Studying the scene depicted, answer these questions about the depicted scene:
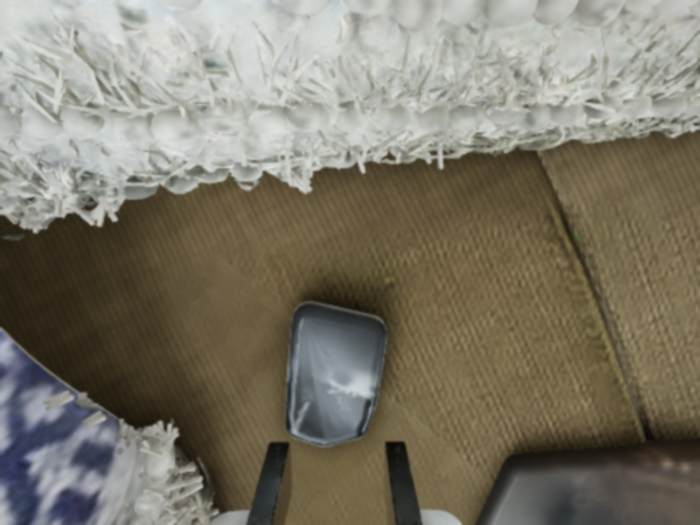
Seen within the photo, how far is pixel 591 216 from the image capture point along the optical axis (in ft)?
0.702

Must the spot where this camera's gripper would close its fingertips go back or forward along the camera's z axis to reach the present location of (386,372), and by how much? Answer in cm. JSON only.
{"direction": "forward", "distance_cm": 7.1}

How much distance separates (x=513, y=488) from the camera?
0.677 ft

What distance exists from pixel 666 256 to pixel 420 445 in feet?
0.548

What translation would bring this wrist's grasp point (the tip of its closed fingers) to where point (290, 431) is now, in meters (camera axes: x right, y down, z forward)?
(-0.027, 0.016, 0.065)

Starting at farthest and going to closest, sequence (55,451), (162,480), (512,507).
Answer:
1. (512,507)
2. (162,480)
3. (55,451)

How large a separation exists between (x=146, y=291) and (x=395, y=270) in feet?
0.442

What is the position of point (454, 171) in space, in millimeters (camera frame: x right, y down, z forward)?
(56, -49, 214)

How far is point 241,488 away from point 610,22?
0.860 feet

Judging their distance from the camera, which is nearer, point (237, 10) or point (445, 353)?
point (237, 10)

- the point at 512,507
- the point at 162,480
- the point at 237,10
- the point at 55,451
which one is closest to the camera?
the point at 237,10

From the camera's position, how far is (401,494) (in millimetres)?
116

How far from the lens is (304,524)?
8.53 inches

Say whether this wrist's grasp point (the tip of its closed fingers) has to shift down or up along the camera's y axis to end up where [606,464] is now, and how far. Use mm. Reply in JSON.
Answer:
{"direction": "down", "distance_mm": 32}

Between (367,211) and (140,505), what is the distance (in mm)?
172

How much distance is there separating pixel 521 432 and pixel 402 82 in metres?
0.190

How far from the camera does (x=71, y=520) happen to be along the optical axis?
15.6 centimetres

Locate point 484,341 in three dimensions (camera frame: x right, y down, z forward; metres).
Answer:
(0.073, 0.042, 0.215)

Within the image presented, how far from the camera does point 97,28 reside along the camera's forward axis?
0.107m

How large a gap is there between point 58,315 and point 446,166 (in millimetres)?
224

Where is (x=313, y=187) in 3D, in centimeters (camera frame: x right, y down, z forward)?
(-1.9, -4.0, 21.4)

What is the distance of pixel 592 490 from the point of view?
0.677 ft

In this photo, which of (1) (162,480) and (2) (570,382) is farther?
(2) (570,382)

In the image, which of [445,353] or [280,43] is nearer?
[280,43]

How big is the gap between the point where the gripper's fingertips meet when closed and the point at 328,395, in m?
0.063

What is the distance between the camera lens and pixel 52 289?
21.6 centimetres

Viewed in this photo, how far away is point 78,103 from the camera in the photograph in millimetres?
119
